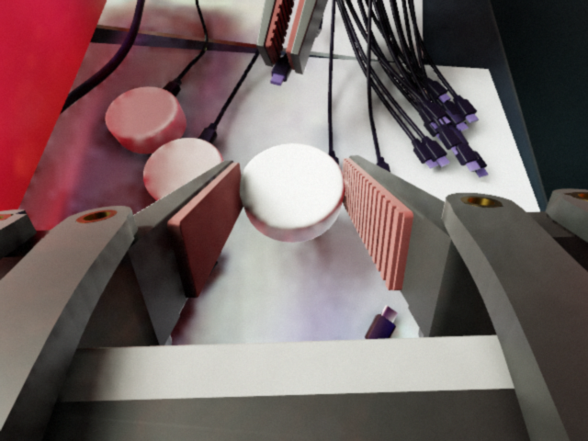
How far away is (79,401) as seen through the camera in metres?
0.020

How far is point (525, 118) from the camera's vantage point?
1.152 m

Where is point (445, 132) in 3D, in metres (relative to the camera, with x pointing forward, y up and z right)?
(0.177, 0.060, 0.104)

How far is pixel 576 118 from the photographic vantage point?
1.156 m

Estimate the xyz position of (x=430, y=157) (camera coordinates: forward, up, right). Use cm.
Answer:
(17.6, 4.3, 9.3)

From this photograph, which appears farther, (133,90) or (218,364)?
(133,90)

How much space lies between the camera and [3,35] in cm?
12.8

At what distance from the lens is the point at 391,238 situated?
0.202 ft

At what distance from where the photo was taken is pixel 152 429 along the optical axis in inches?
0.73

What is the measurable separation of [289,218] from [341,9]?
19.6 cm

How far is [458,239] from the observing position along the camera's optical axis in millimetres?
38

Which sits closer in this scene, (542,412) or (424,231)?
(542,412)

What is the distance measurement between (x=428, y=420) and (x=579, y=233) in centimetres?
4.3

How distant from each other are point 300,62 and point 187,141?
0.278 feet

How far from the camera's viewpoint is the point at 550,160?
3.496 feet

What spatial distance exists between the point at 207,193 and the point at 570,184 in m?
1.471

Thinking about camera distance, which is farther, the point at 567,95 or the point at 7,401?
the point at 567,95
